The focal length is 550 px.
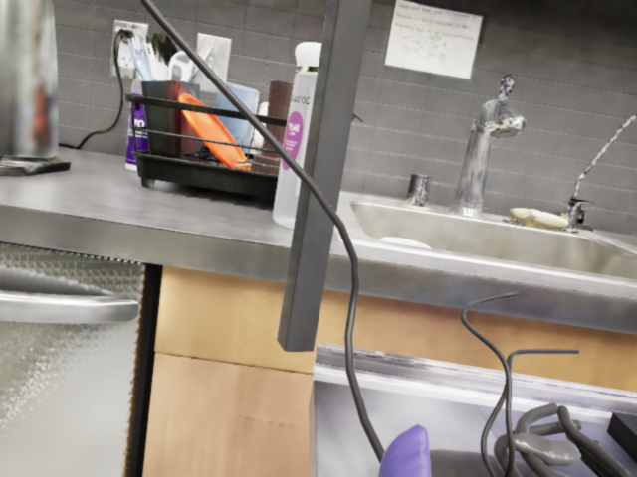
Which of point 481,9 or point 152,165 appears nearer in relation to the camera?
point 152,165

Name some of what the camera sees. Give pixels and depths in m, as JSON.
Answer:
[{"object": "small thin faucet", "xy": [610, 141], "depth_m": 0.988}, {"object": "black dish rack", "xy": [137, 128], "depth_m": 0.743}, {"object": "large chrome faucet", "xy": [504, 124], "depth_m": 0.757}]

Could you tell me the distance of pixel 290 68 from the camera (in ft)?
3.649

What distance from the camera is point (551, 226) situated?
3.407ft

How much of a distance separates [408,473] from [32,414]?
519mm

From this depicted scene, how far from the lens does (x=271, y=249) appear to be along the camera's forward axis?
562 mm

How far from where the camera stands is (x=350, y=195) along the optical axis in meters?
1.081

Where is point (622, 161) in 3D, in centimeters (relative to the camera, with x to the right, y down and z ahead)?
(65.0, -16.5, 116.7)

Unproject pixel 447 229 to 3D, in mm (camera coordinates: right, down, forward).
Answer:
(242, -18, 1024)

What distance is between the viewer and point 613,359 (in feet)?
2.041

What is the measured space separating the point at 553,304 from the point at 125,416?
0.478 meters

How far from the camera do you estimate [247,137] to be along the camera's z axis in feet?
3.438

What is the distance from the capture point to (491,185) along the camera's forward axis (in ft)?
3.841

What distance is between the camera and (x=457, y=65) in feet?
3.654

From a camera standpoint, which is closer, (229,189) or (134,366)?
(134,366)

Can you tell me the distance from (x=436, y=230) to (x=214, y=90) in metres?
0.528

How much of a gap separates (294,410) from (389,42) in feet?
2.564

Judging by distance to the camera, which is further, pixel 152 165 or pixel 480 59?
pixel 480 59
